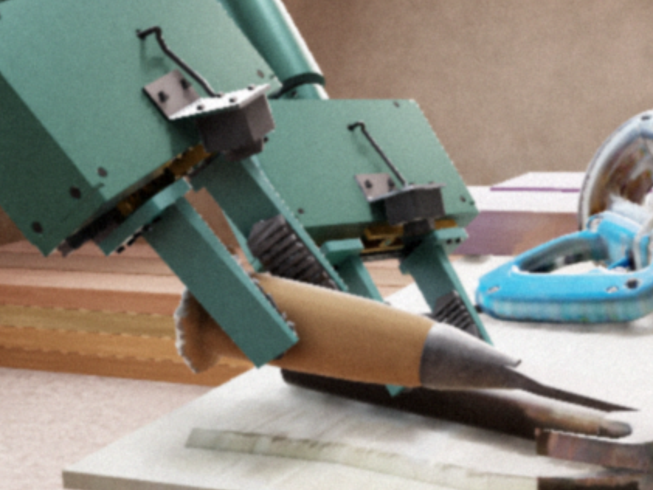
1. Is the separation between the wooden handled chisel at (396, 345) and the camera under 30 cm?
No
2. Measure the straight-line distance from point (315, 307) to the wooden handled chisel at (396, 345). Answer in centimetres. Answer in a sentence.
It comes to 3.9 cm.
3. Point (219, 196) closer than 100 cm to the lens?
Yes
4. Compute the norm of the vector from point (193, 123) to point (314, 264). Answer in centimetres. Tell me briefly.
approx 8.3 cm
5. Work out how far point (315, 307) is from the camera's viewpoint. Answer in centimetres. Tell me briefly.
Looks like 55.3 cm.
